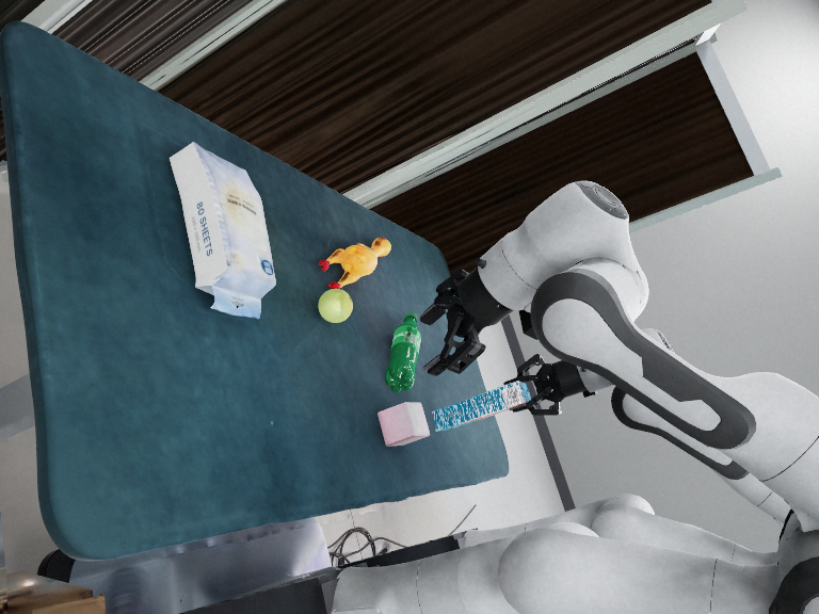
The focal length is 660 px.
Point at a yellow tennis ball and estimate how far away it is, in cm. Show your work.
Position in the image: (337, 300)
Edges: (319, 305), (352, 305)
Size in pixels = 352 - 319 = 33 px
Actual size ≈ 6.4 cm
Distance = focal length · actual size / size in pixels = 660 · 6.4 / 33 = 128.0 cm
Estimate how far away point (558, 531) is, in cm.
85.1
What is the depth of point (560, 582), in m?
0.784
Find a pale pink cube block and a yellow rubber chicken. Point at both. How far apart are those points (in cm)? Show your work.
Pale pink cube block: at (412, 423), depth ≈ 129.3 cm
Yellow rubber chicken: at (358, 255), depth ≈ 140.3 cm
Offset across the image ≈ 35.7 cm
Depth offset = 140.3 - 129.3 = 11.0 cm
Straight-line distance = √(offset across the image² + depth offset²) = √(35.7² + 11.0²) = 37.4 cm
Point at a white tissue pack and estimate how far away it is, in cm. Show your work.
Position in the image: (237, 256)
Edges: (209, 151), (243, 316)
Size in pixels = √((243 - 209)² + (316 - 151)²) = 168 px
Actual size ≈ 26.9 cm
Distance = focal length · actual size / size in pixels = 660 · 26.9 / 168 = 105.7 cm
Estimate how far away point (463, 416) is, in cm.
143.4
